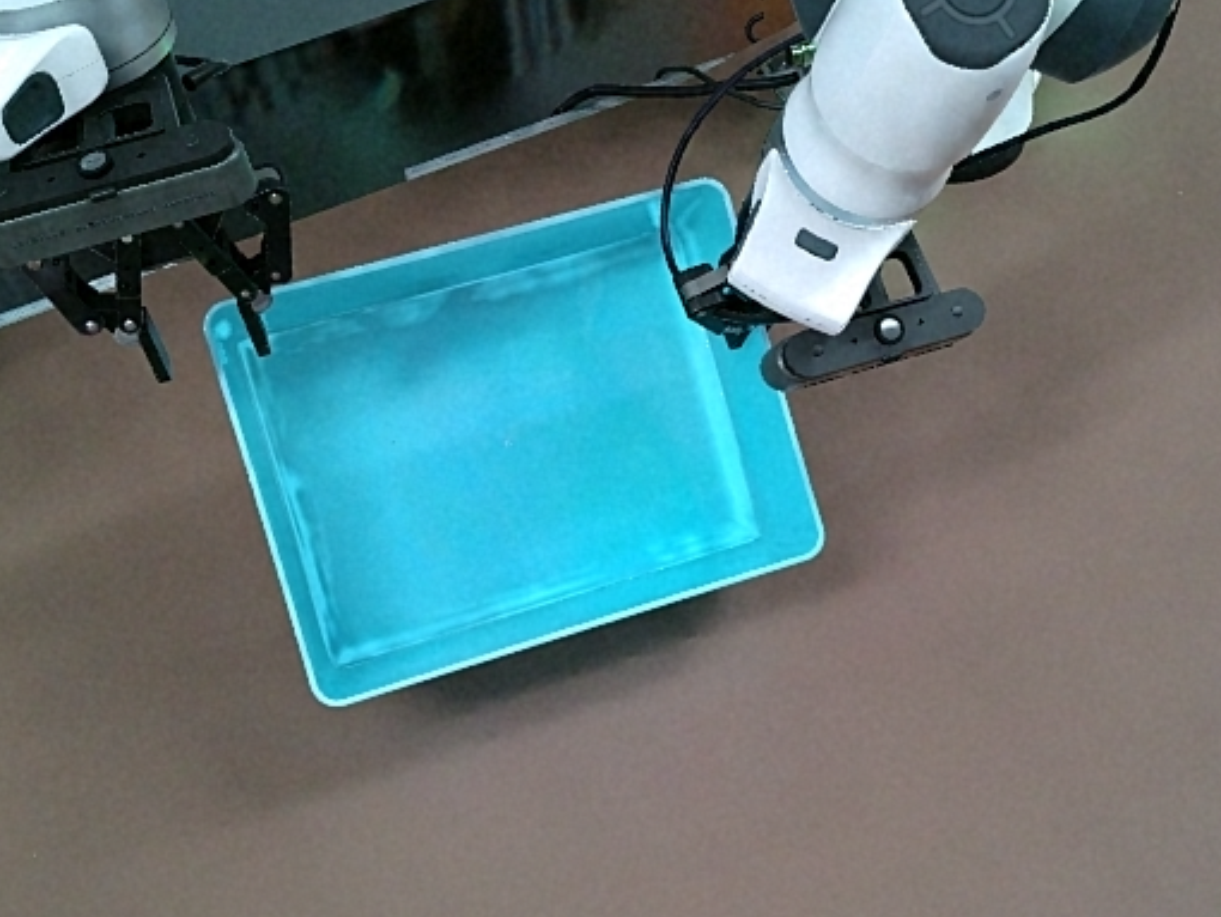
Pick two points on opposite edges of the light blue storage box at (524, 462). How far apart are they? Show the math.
Physical size ≈ 24.4 cm
Opposite edges: (458, 241), (575, 631)
Size in the image = √((575 − 458)² + (631 − 241)²) = 407 px
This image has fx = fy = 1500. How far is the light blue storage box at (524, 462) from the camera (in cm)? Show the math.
Depth = focal length × physical size / size in the image = 1500 × 24.4 / 407 = 89.9 cm
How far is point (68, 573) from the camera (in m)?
1.07
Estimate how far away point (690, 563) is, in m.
0.99
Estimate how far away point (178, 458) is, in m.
1.13
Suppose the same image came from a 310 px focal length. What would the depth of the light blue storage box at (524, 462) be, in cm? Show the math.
Depth = focal length × physical size / size in the image = 310 × 24.4 / 407 = 18.6 cm
